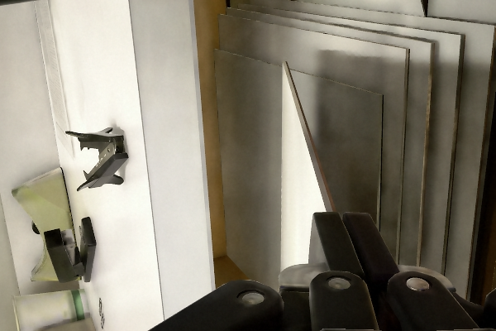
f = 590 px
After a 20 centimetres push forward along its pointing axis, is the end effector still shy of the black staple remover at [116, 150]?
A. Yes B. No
A. Yes

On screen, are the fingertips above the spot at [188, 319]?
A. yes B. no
A. yes

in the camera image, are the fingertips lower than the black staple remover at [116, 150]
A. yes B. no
A. yes

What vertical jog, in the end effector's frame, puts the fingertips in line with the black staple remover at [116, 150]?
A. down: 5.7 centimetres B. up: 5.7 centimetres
A. down: 5.7 centimetres

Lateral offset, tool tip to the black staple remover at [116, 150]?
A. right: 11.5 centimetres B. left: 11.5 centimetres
B. left: 11.5 centimetres

